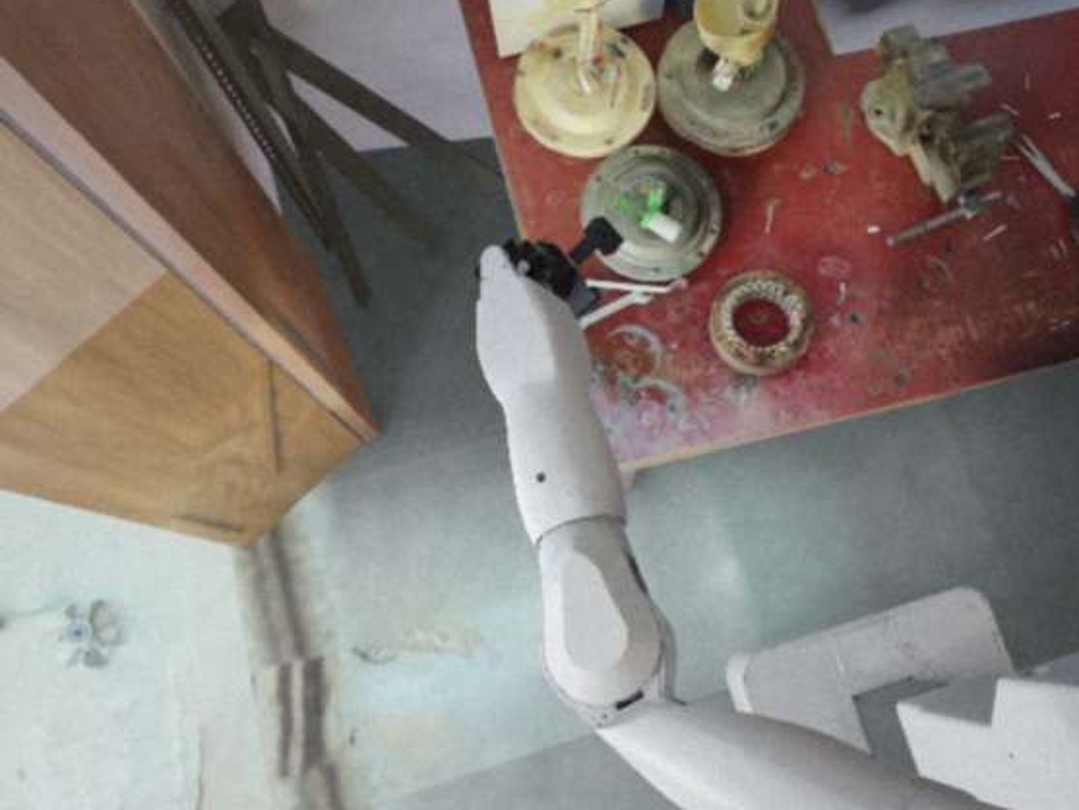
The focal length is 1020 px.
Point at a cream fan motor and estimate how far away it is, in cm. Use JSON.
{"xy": [556, 95], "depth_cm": 147.4}
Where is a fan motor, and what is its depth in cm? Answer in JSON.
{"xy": [704, 78], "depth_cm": 148.5}
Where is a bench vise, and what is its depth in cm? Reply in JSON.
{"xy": [973, 155], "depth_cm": 141.1}
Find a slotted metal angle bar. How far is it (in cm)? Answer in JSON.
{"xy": [194, 6], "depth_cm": 160.9}
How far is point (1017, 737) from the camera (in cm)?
110.1
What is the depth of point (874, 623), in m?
1.923
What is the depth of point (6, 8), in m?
0.809
